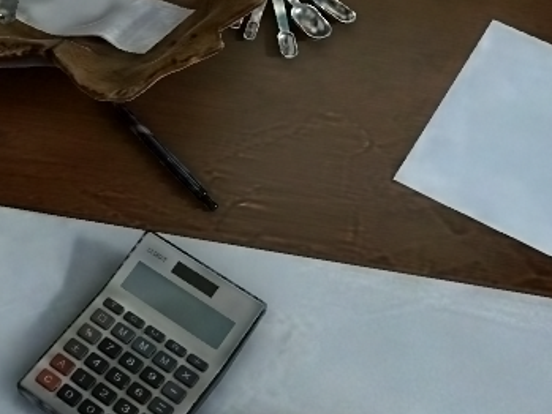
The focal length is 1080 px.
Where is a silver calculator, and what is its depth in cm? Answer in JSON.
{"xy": [119, 402], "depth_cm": 69.2}
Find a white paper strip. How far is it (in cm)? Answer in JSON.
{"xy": [71, 5], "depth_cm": 92.0}
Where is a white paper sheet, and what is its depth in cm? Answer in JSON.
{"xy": [543, 171], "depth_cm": 85.5}
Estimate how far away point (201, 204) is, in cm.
81.5
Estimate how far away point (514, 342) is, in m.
0.753
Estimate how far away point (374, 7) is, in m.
0.964
